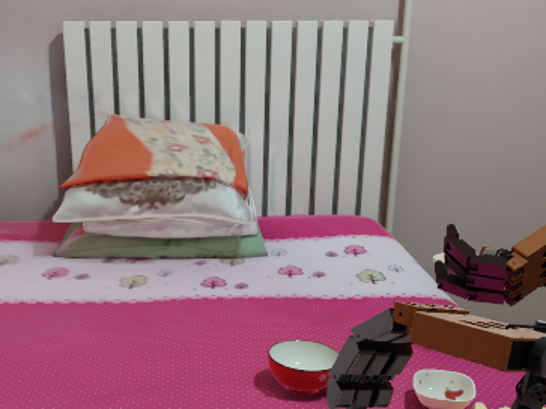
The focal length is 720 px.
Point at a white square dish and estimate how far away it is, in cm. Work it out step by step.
Position in the image: (438, 390)
Opposite edges: (415, 390), (474, 390)
Size in pixels = 474 - 415 = 59 px
Actual size: about 10.0 cm
Distance = focal length * actual size / size in pixels = 720 * 10.0 / 59 = 122.0 cm
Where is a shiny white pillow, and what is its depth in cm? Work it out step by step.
Position in the image: (157, 200)
Opposite edges: (63, 198), (246, 201)
Size in pixels = sqrt((246 - 63)^2 + (201 - 198)^2) = 183 px
Actual size: about 49.4 cm
Distance = focal length * actual size / size in pixels = 720 * 49.4 / 183 = 194.4 cm
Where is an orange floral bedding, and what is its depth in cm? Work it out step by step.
Position in the image: (169, 151)
Opposite edges: (82, 151), (243, 154)
Size in pixels = sqrt((243 - 82)^2 + (154 - 151)^2) = 161 px
Actual size: about 47.0 cm
Distance = focal length * actual size / size in pixels = 720 * 47.0 / 161 = 210.2 cm
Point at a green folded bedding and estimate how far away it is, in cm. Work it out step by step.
Position in the image: (245, 245)
Opposite edges: (62, 241), (263, 241)
Size in pixels = 263 - 62 = 201 px
Actual size: about 56.5 cm
Distance = focal length * actual size / size in pixels = 720 * 56.5 / 201 = 202.4 cm
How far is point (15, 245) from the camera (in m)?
2.095
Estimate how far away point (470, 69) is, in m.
2.418
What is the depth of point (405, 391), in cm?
131.5
